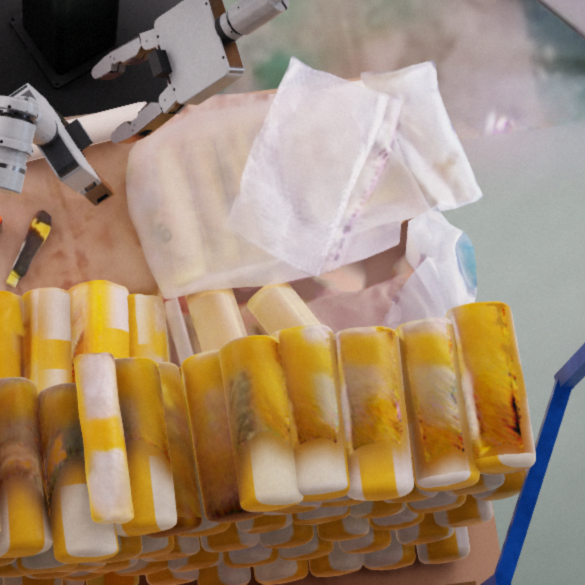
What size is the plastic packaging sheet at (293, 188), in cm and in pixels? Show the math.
Physical size ≈ 33.3 cm
Edges: (267, 252), (340, 78)
Size in pixels = sqrt((340 - 267)^2 + (252 - 78)^2) = 189 px
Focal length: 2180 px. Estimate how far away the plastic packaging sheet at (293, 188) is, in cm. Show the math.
Depth = focal length * physical size / size in pixels = 2180 * 33.3 / 189 = 384.1 cm
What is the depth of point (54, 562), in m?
3.132
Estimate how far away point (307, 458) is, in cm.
315.2
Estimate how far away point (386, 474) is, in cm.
315.8
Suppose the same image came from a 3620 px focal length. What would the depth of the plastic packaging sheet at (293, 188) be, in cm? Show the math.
Depth = focal length * physical size / size in pixels = 3620 * 33.3 / 189 = 637.8 cm
